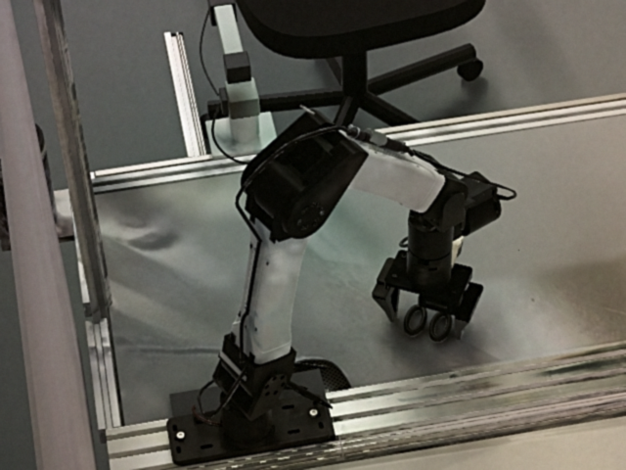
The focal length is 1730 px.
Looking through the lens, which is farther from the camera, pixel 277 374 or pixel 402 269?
pixel 402 269

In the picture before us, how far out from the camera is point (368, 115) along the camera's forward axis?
3.77 meters

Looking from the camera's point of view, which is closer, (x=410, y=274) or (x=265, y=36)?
(x=410, y=274)

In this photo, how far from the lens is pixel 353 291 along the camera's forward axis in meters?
2.37

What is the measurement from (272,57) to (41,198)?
81.95 inches

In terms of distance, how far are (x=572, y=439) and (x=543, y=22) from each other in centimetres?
193.4

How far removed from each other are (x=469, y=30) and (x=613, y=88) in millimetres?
368

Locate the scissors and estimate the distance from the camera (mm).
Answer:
(420, 330), 2303 mm

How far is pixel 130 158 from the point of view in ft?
12.13

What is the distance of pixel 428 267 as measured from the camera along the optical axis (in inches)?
86.48

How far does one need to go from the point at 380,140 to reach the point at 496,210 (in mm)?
270

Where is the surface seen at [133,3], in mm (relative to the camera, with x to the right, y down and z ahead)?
(-421, -543, 4067)

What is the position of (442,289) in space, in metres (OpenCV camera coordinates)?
(0.166, 0.070, 2.226)

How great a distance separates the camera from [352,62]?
3.54 meters

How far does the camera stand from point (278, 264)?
6.516ft

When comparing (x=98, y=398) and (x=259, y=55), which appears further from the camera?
(x=259, y=55)

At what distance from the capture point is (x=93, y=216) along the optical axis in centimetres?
223.9

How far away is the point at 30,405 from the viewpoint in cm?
108.2
